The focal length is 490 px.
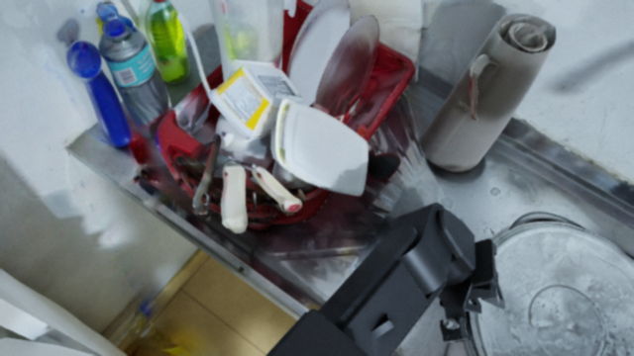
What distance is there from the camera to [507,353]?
28.37 inches

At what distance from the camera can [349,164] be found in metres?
0.691

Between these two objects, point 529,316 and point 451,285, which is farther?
point 529,316

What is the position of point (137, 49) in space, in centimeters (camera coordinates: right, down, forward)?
(-24.9, -17.8, 67.9)

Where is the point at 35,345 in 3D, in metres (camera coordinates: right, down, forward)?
(-0.295, 0.176, 0.514)

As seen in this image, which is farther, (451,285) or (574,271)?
(574,271)

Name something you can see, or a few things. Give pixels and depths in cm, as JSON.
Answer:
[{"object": "blue bottle", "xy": [105, 102], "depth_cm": 73.6}, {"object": "cream handled utensil", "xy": [262, 178], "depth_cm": 70.9}, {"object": "grey bottle", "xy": [142, 82], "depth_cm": 72.6}, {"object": "white tub", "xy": [303, 127], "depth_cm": 68.1}, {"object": "grey-brown flask", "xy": [498, 77], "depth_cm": 66.9}, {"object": "translucent plate", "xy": [342, 67], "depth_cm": 79.7}]

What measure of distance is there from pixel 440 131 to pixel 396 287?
0.375 m

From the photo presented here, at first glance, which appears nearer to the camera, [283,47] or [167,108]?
[167,108]

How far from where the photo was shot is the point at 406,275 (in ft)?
1.709

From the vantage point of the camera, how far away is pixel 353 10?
0.904m

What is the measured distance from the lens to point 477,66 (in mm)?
652

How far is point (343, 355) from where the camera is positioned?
0.443 m

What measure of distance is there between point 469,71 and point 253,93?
0.314 metres

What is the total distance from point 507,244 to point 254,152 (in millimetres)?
435

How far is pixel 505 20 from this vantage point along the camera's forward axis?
0.665 meters

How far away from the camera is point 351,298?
1.651 feet

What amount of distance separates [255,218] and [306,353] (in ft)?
0.995
